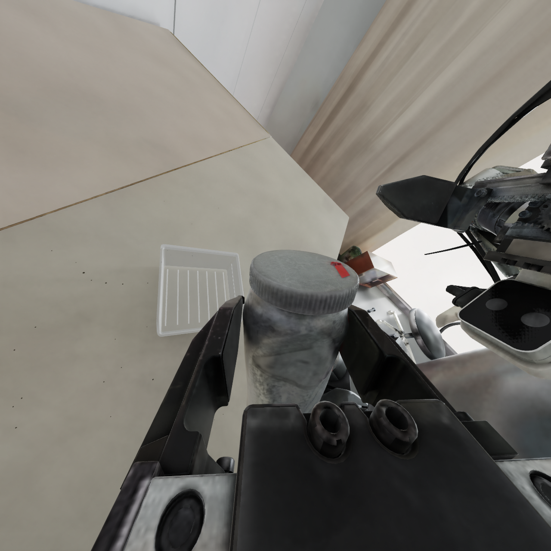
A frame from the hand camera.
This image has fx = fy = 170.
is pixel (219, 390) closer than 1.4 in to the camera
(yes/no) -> No.
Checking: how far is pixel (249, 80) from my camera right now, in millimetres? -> 954
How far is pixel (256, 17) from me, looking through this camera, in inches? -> 28.6
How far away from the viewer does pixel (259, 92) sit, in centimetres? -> 110.0
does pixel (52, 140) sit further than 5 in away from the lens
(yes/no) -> Yes.
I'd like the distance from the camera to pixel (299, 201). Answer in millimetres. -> 502
